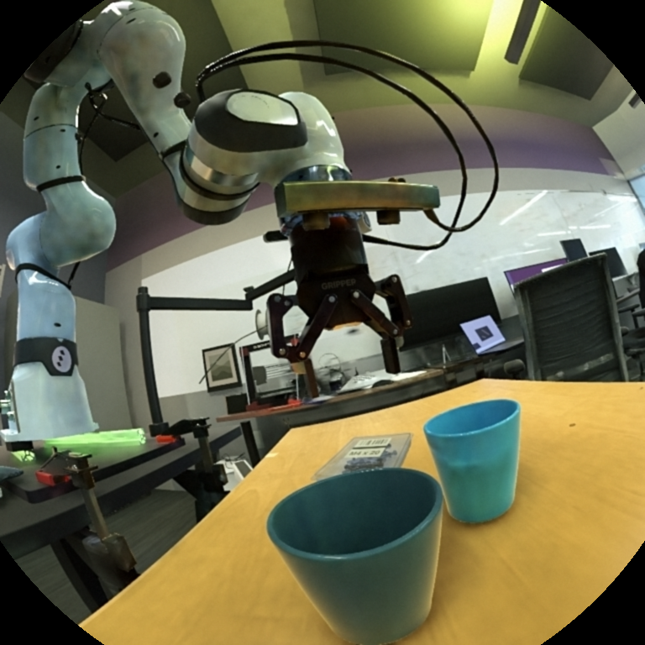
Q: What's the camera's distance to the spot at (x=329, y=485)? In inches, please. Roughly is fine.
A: 5 inches, roughly.
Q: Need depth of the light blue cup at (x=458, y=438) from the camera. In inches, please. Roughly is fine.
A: Close to 6 inches.
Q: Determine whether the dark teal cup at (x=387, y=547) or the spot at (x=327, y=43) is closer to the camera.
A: It looks like the dark teal cup at (x=387, y=547) is nearer.
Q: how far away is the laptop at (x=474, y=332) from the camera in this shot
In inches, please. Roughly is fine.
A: I'd estimate 59 inches.
